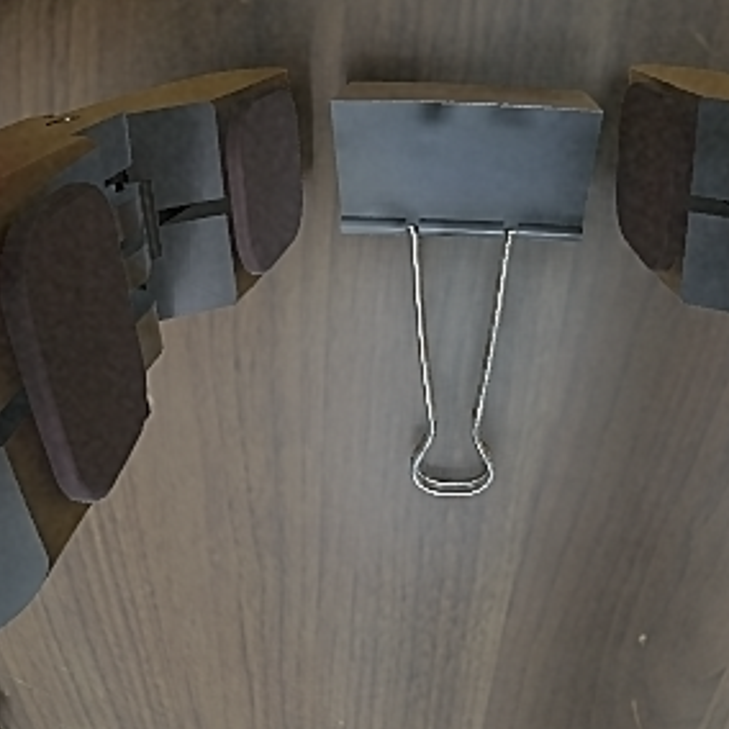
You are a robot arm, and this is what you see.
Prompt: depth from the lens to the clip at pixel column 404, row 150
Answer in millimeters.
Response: approximately 140 mm

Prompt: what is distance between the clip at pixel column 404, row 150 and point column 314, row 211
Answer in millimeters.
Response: approximately 34 mm

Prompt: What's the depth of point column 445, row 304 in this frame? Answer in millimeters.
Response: approximately 172 mm

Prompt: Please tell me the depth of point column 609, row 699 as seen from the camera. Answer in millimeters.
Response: approximately 220 mm

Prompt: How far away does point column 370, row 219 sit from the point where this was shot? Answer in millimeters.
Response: approximately 154 mm

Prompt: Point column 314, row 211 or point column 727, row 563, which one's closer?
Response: point column 314, row 211

